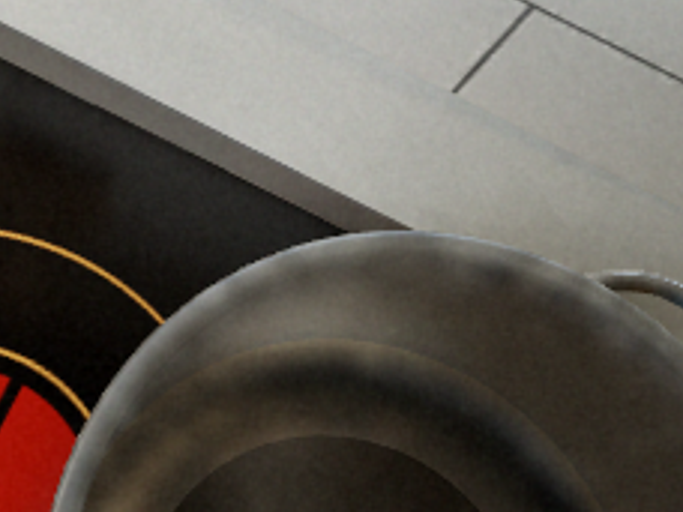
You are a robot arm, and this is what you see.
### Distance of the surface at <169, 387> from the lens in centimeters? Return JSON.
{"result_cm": 22.3}

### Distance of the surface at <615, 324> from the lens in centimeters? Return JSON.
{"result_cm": 21.0}

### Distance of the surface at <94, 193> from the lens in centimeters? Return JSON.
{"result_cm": 24.3}

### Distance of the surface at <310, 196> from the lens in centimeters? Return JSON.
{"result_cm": 25.9}

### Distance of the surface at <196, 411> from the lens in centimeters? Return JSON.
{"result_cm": 23.2}

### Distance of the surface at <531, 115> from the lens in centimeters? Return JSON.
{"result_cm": 28.0}

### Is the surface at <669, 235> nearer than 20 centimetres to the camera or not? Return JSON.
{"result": false}

